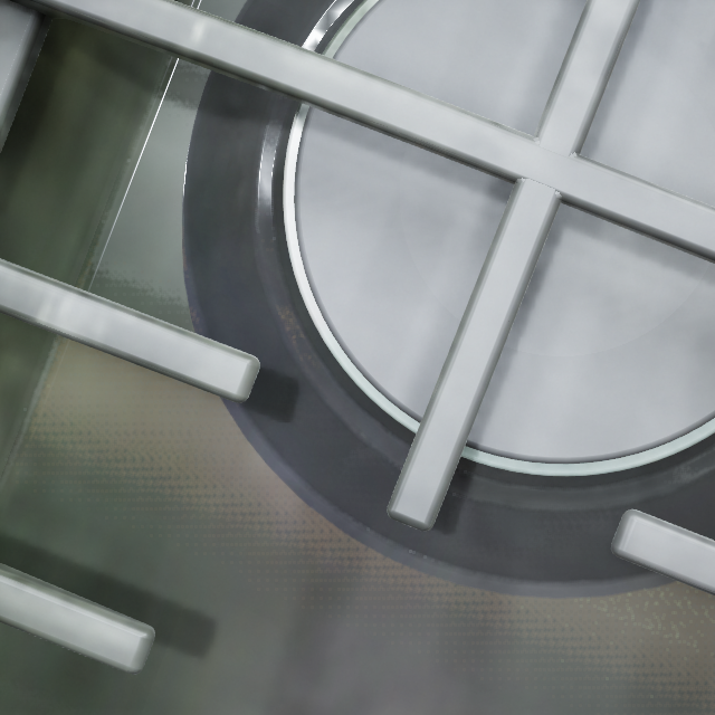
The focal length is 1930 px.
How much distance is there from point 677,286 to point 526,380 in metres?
0.037

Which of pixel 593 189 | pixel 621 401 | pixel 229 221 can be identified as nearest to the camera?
pixel 593 189

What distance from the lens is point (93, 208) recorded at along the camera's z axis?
17.41 inches

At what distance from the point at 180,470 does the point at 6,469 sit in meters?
0.041

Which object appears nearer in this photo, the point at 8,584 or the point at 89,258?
the point at 8,584

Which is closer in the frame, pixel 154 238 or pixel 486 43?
pixel 486 43

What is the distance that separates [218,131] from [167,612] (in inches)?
4.38

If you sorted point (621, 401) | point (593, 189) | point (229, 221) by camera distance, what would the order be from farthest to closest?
point (229, 221) → point (621, 401) → point (593, 189)

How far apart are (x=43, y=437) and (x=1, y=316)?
0.034m

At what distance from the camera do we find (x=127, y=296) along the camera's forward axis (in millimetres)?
446

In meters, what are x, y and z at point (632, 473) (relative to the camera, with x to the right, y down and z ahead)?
(0.059, 0.025, 0.415)

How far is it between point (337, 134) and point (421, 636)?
4.64 inches

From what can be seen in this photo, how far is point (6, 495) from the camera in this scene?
0.448m

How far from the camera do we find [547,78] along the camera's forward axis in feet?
1.314

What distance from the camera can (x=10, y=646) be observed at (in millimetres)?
449

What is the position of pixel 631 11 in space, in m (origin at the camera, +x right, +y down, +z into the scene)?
(0.052, -0.066, 0.366)

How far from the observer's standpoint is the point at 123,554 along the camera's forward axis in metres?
0.447

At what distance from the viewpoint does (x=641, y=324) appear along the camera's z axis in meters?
0.399

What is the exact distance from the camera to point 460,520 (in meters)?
0.428

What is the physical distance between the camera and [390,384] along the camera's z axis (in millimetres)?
404

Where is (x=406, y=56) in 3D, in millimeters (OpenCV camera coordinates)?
(10, -63, 403)

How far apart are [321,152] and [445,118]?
0.044 meters

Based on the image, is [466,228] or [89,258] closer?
[466,228]
